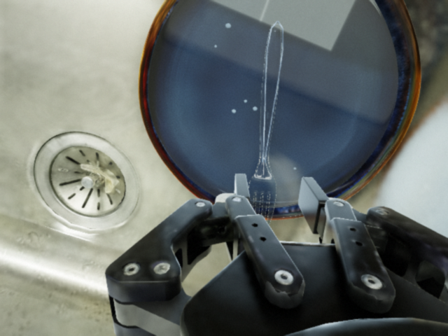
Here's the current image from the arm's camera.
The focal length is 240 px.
What gripper opening do I need for the sink strainer at (96,191)? No need to be exact. Say it as you would aloud.
=> eight centimetres
Distance of the clear fork at (265,185) from the lens? No need to be exact. Say it as you would aloud.
=> twenty-two centimetres
In this picture, how far from the camera is the sink strainer at (96,191)? No need to be exact. Say it as you would aloud.
=> twenty-nine centimetres
